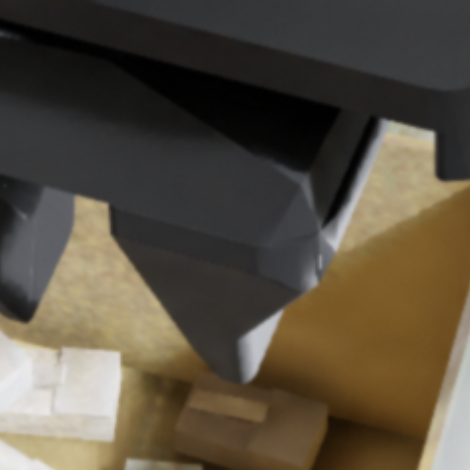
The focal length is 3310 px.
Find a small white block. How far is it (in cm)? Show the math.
Position in the image: (83, 410)
Edge pixels: (48, 435), (55, 351)
Apparent span = √((55 − 48)² + (435 − 351)²) = 84 px
True span ≈ 1.3 cm
Depth = focal length × true span ÷ apparent span = 3310 × 1.3 ÷ 84 = 51.2 cm
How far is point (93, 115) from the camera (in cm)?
29.1
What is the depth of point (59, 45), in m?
0.287
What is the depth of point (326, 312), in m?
0.493
